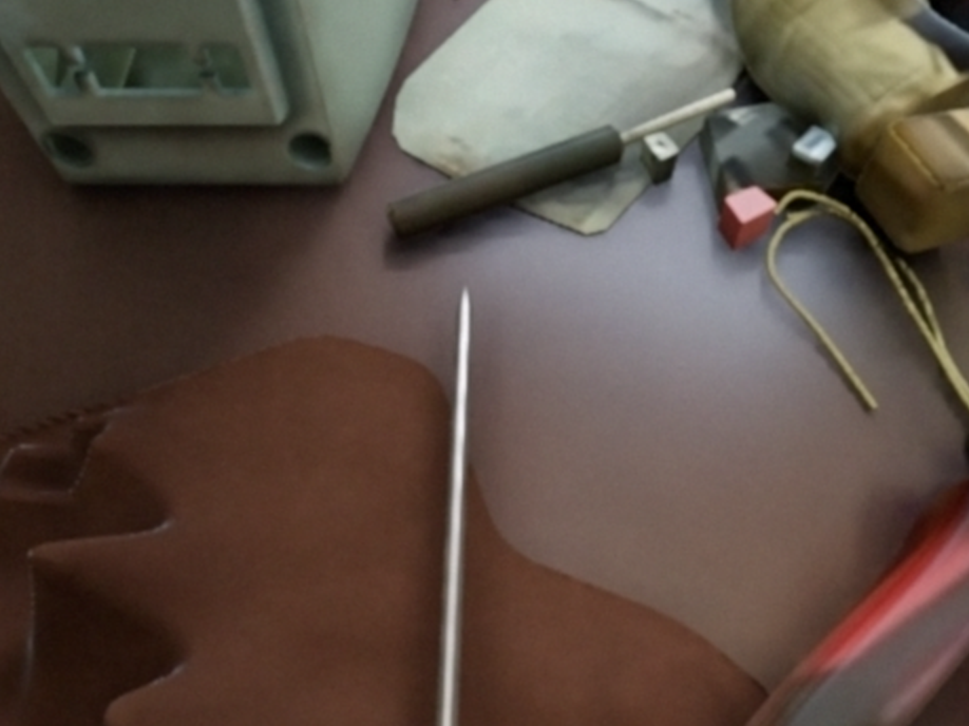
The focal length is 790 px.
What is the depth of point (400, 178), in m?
0.187
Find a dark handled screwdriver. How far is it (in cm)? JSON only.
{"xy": [522, 178], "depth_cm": 17.5}
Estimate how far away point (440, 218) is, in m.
0.173
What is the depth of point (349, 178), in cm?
18.7
